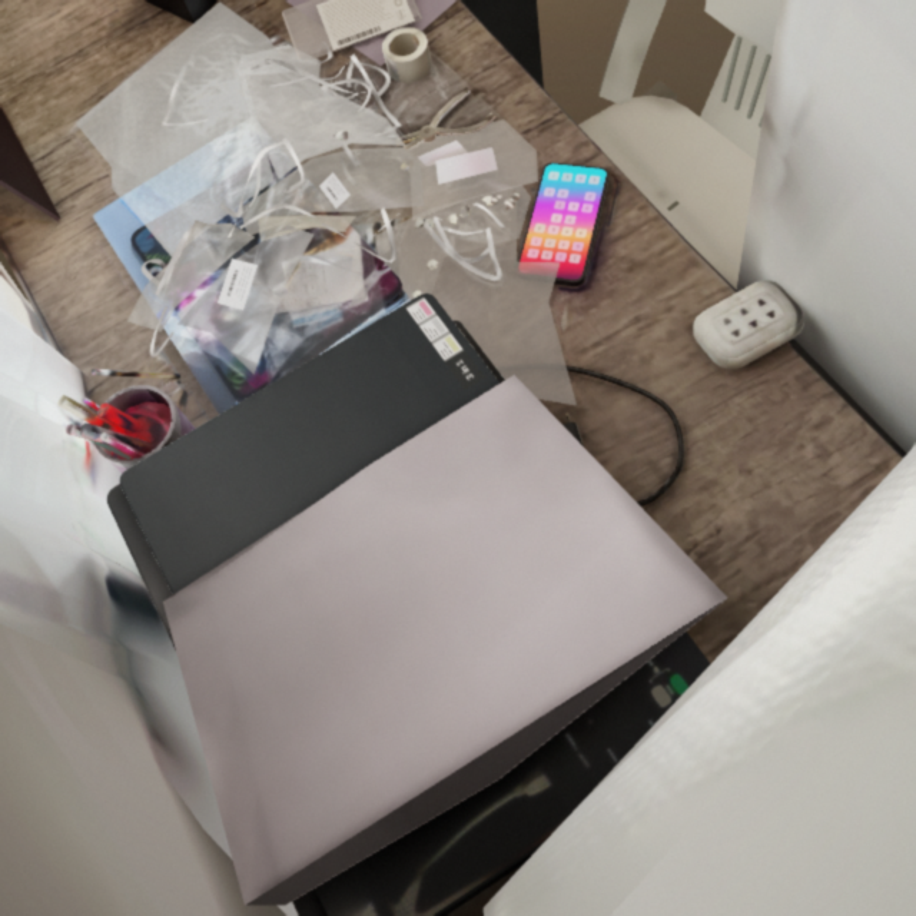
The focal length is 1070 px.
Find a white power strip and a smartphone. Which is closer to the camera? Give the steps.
White power strip: pixel (762, 304), depth ≈ 102.7 cm
Smartphone: pixel (576, 196), depth ≈ 113.5 cm
Compare the depths: 102.7 < 113.5
Answer: white power strip
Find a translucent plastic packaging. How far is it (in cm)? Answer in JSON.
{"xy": [171, 191], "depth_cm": 118.1}
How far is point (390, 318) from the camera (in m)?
0.93
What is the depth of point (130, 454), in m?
0.97
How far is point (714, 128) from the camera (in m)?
1.53
